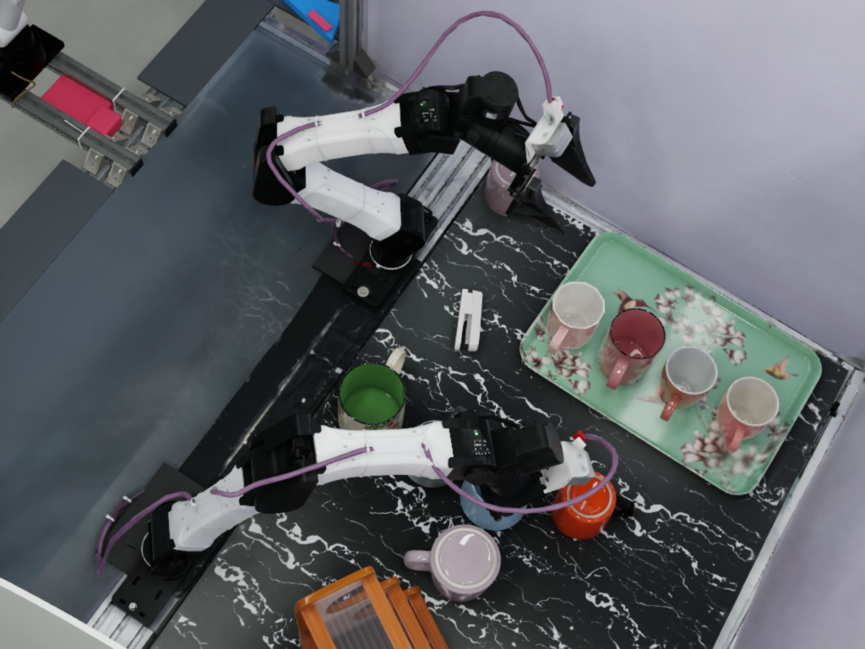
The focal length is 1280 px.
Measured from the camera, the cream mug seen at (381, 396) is seven feet away.
